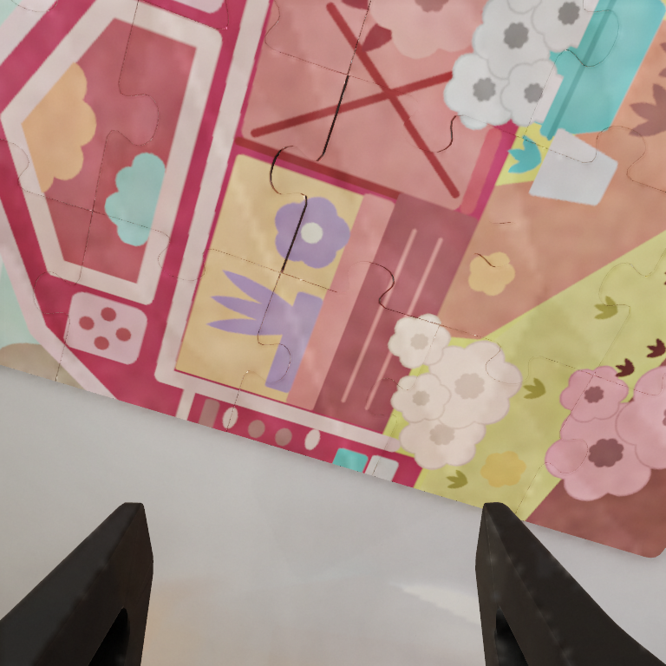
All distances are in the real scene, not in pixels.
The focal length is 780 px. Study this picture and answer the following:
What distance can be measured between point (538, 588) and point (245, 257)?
5.00 inches

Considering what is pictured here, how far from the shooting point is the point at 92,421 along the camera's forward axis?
22.3cm

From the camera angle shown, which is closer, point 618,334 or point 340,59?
point 340,59

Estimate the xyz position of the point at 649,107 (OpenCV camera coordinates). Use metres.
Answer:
(0.073, -0.052, 0.180)

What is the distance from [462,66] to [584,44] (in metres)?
0.03

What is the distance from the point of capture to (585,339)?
0.21 meters

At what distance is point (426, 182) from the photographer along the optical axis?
18.9 cm

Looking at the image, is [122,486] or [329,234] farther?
[122,486]

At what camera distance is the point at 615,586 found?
246 millimetres

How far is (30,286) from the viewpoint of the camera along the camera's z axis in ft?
0.66

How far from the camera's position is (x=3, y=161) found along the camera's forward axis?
0.618 ft

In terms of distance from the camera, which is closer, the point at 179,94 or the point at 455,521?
the point at 179,94

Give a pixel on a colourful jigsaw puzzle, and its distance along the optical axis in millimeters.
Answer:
(421, 239), 195 millimeters

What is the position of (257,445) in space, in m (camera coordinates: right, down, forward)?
(-0.022, 0.033, 0.226)

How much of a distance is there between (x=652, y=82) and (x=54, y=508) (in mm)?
202

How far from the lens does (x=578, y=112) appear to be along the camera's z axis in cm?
18.1

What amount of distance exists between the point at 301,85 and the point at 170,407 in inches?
3.72

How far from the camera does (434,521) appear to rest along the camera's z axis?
0.24 meters
